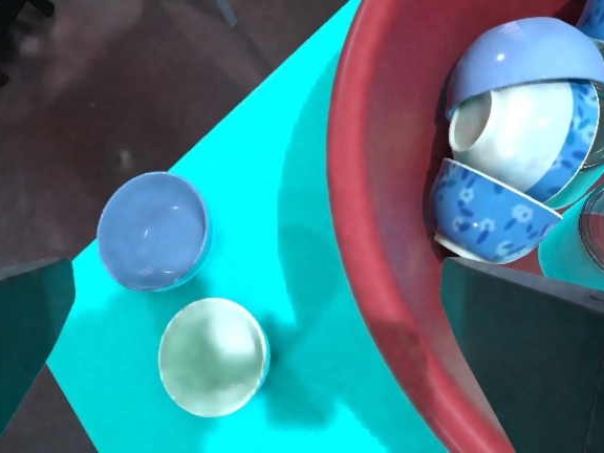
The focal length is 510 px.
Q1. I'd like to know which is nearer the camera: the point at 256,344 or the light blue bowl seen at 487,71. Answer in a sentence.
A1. Of the point at 256,344 and the light blue bowl seen at 487,71, the shallower in depth is the light blue bowl seen at 487,71.

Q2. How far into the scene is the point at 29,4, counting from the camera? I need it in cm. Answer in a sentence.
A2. Seen from the camera, the point at 29,4 lies at a depth of 147.9 centimetres.

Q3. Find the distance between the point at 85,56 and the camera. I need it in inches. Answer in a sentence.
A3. Looking through the camera, the point at 85,56 is about 54.4 inches away.

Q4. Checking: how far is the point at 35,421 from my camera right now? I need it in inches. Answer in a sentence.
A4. The point at 35,421 is at a depth of 45.3 inches.

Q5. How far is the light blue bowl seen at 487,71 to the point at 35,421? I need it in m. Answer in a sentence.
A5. The light blue bowl seen at 487,71 and the point at 35,421 sit about 1.247 metres from each other.

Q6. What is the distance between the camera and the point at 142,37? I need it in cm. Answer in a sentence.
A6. From the lens, the point at 142,37 is about 135.4 centimetres away.

